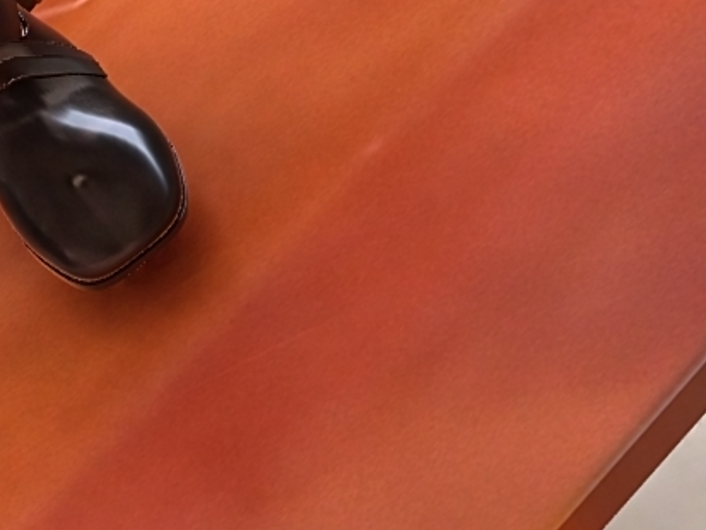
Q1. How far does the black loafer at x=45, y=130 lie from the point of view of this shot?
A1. Roughly 157 centimetres.

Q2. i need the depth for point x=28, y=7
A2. Point x=28, y=7 sits about 165 centimetres away.

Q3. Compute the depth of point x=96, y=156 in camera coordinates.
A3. It's roughly 157 centimetres from the lens.

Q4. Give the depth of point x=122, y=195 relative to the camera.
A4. Around 156 centimetres.

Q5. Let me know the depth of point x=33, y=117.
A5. About 158 centimetres.

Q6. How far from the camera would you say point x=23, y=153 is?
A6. Looks like 157 centimetres.

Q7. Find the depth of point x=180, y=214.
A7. Its depth is about 156 centimetres.

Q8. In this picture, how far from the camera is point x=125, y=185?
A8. That's 156 centimetres.

